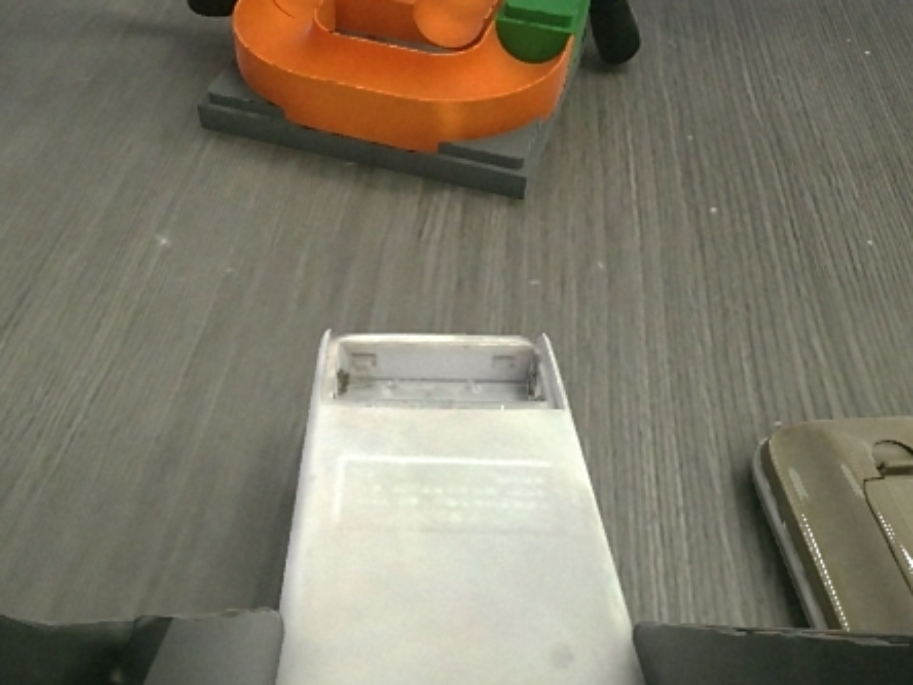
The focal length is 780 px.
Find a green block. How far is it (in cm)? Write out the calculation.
Location: (550, 21)
Opposite edges: (502, 4), (581, 35)
Size in pixels = √((581 - 502)² + (35 - 4)²) = 85 px
Real size ≈ 3.2 cm
Distance from the camera = focal length × real size / size in pixels = 780 × 3.2 / 85 = 29.4 cm
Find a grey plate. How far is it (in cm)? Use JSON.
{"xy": [515, 155], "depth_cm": 26.9}
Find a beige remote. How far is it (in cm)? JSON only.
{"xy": [807, 527], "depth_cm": 18.5}
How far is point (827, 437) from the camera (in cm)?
19.1
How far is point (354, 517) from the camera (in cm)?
13.2
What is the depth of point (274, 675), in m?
0.11
